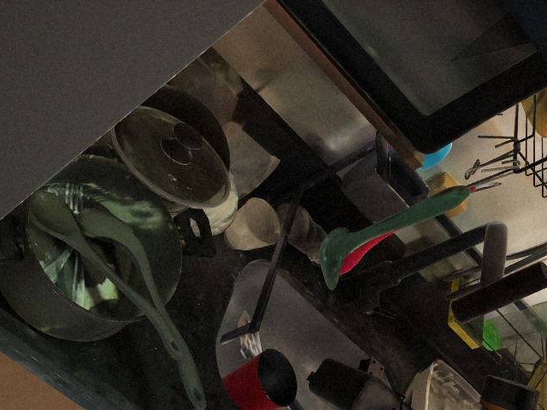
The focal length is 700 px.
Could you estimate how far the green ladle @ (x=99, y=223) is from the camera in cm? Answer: 83.1
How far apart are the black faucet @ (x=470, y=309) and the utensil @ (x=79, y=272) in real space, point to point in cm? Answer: 49.6
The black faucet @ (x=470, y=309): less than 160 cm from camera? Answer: Yes
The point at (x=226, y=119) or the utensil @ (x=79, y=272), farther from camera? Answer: point at (x=226, y=119)
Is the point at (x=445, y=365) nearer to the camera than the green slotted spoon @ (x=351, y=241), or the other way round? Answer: green slotted spoon @ (x=351, y=241)
